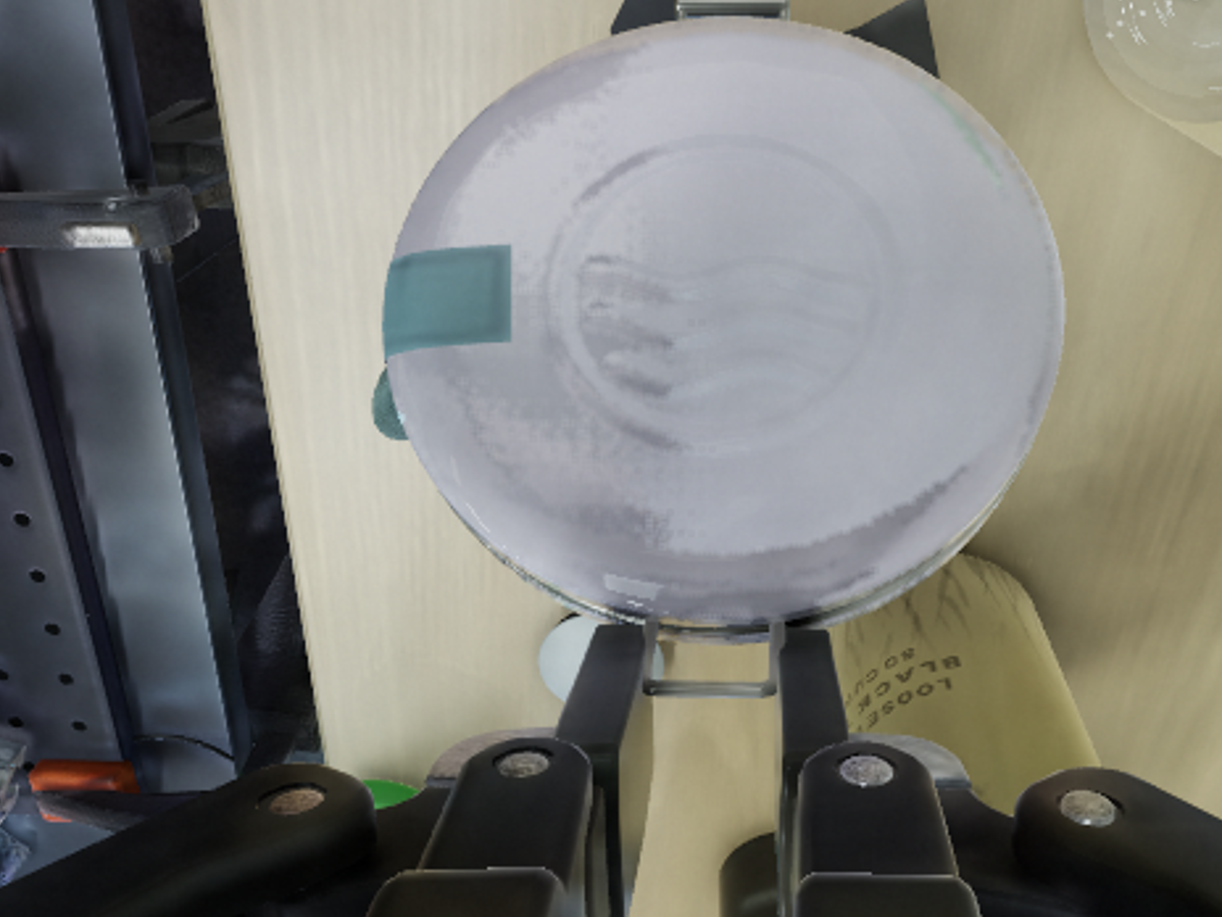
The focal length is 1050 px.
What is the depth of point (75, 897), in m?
0.07
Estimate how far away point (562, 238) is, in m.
0.14
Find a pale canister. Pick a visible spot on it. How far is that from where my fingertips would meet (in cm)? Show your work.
Where the fingertips would meet: pixel (714, 691), depth ≈ 14.0 cm
Pale canister: pixel (783, 420), depth ≈ 13.4 cm
Ahead = object depth - fingertip depth = 13.4 - 14.0 = -0.6 cm
Right of the fingertips ≈ 0.9 cm
Down from the fingertips ≈ -3.6 cm
Distance = sqrt(ahead^2 + right^2 + down^2) = sqrt((-0.6)^2 + 0.9^2 + (-3.6)^2) = 3.8 cm
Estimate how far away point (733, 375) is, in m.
0.14
